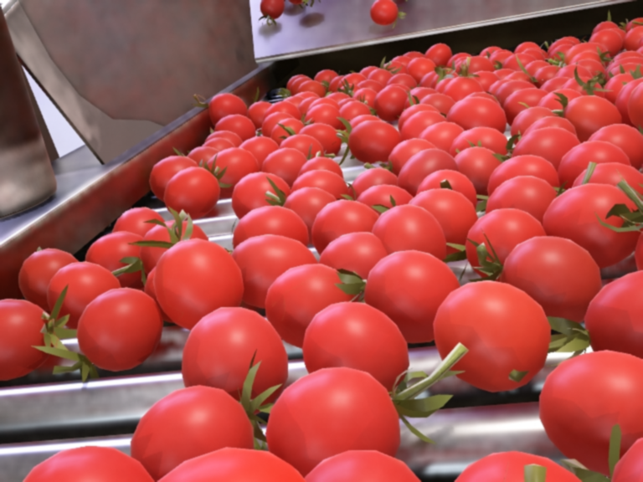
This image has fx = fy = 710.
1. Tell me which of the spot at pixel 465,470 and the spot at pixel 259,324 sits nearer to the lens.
The spot at pixel 465,470.
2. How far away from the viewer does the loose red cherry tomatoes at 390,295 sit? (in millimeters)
About 199 mm.
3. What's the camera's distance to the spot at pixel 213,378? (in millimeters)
About 176 mm.
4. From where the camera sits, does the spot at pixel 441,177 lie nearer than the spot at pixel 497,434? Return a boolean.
False
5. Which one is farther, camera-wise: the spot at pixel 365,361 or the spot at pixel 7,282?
The spot at pixel 7,282.
